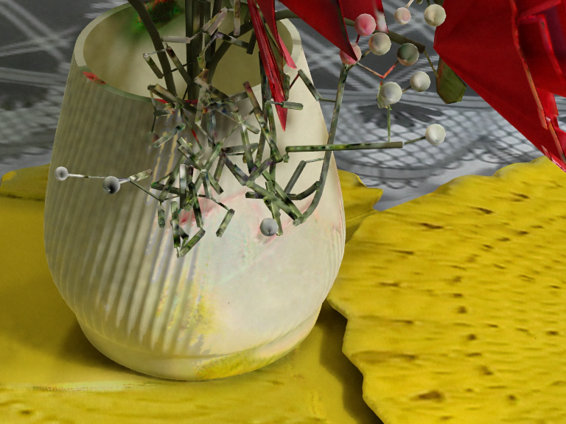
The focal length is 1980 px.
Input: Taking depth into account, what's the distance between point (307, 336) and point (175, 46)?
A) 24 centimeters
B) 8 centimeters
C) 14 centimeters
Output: C
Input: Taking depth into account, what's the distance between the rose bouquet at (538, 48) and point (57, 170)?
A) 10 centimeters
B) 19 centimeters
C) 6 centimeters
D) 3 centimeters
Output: B
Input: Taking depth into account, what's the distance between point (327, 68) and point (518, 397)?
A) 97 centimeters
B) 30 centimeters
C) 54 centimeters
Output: B
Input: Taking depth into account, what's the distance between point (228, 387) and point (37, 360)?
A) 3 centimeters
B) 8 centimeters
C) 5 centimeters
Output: B
